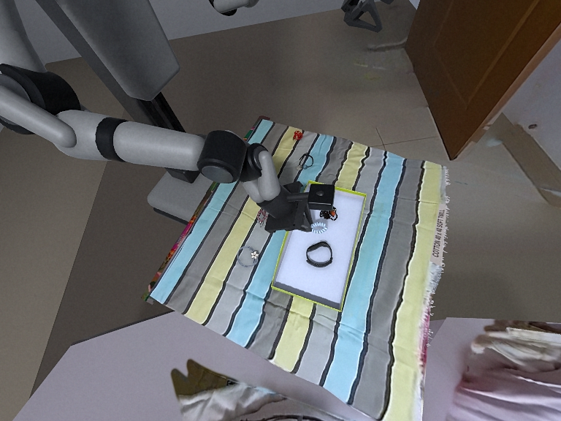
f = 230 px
(1) How far from point [510, 387] is the black wristband @ [312, 248] in centimetres?
Solution: 43.1
(2) Would point [150, 152] be more than 50 cm from the camera in this shot? Return a boolean.
Solution: false
(3) I'd like to know how much farther point [185, 342] is than the black wristband @ [312, 248] from where the camera is. I need it in centimetres.
Solution: 8.8
(4) What's the camera depth reading for point [449, 336] in centimetres?
Solution: 50.0
(5) What's the camera depth reading for point [510, 387] in centimetres?
Solution: 42.0
